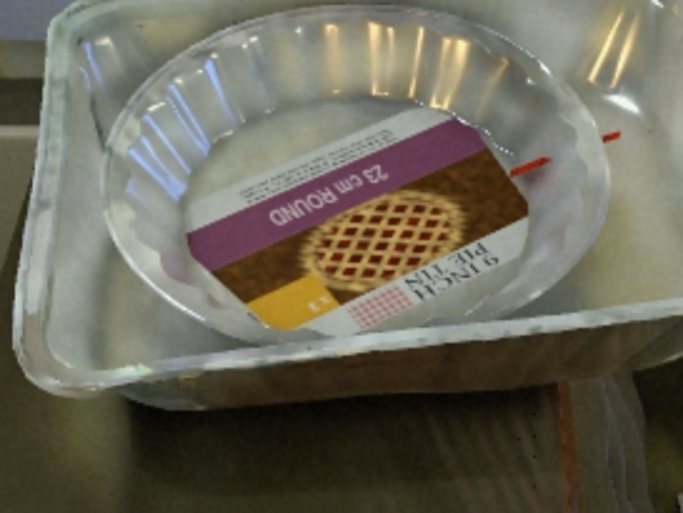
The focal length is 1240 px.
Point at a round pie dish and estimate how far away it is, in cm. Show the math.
Position in the image: (228, 206)
Opposite edges: (100, 197), (607, 142)
Apparent size = sqrt((607 - 100)**2 + (197 - 142)**2) = 510 px
True size ~ 23.2 cm
Depth = focal length * true size / apparent size = 1240 * 23.2 / 510 = 56.4 cm
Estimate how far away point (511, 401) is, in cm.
53.8
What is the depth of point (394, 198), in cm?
59.5
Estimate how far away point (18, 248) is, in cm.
59.3
